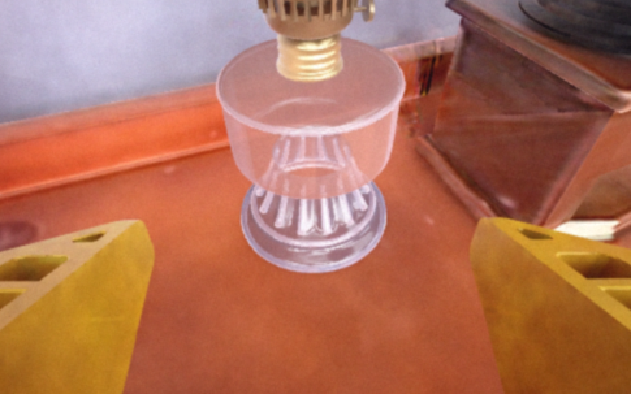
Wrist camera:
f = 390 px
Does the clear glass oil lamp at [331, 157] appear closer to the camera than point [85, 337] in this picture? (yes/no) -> No
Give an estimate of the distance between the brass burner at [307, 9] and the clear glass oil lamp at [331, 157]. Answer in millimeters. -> About 44 mm.
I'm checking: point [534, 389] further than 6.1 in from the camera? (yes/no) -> No
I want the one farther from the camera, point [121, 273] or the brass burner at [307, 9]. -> The brass burner at [307, 9] is the more distant one.
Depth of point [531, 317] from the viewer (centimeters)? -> The depth is 7.8 cm.
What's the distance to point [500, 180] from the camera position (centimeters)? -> That's 18.2 cm.
